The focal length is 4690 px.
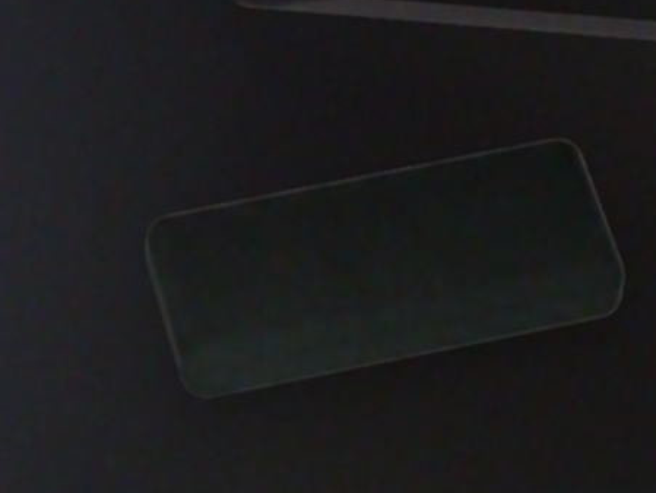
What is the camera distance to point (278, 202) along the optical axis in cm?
161.0

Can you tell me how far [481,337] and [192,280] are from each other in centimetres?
10.1

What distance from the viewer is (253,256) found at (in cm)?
159.6

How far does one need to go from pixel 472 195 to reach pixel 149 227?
0.366 ft

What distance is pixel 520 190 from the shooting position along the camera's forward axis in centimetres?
161.5

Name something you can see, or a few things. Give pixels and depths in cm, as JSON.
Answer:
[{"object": "dark green rectangular case", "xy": [322, 297], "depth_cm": 158.7}]

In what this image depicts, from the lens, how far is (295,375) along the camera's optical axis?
1.590 metres

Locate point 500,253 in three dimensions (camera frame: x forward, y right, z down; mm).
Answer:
(1599, 59, 2)

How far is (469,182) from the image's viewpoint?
1617 mm

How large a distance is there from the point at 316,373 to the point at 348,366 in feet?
0.037

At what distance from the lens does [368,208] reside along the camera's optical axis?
1.610 metres

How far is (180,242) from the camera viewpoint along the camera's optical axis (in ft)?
5.247

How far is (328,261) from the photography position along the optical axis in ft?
5.236

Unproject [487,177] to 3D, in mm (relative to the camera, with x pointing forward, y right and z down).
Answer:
(1618, 55, -24)

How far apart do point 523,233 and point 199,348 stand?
0.121m
